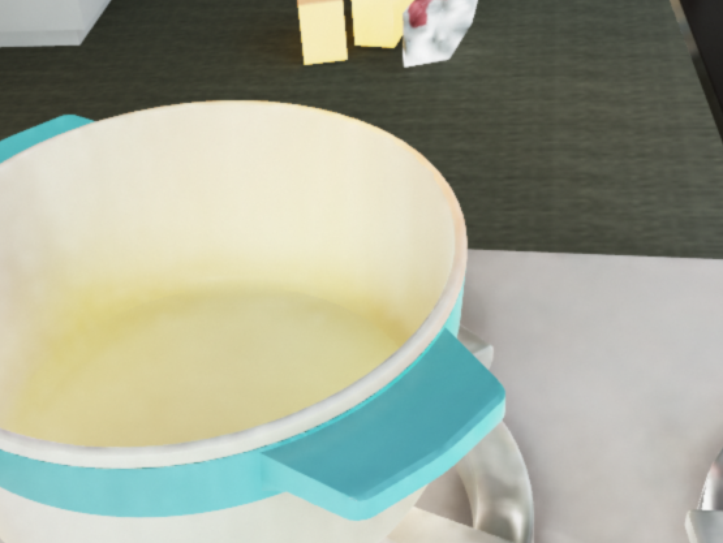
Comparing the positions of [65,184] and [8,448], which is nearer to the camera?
[8,448]

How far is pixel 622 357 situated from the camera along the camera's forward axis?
0.328m

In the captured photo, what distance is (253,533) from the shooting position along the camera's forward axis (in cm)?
20.9

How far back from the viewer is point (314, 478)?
0.618 ft

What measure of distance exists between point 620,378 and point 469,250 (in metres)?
0.074

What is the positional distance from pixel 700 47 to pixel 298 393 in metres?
0.990

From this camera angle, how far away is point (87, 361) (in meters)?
0.296

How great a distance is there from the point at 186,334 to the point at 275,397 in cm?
3.8

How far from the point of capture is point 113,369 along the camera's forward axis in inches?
11.53

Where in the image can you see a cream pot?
(297,397)

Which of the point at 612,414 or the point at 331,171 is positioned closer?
the point at 331,171

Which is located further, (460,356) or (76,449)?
(460,356)

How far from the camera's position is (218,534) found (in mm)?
207

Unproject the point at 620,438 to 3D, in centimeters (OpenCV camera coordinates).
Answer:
(6.9, 4.5, 30.2)

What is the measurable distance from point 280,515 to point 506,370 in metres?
0.132

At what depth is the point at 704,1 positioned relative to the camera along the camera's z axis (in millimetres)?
1246

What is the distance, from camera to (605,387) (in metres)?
0.318

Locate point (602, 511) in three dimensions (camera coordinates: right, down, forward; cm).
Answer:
(6.1, 6.1, 28.3)
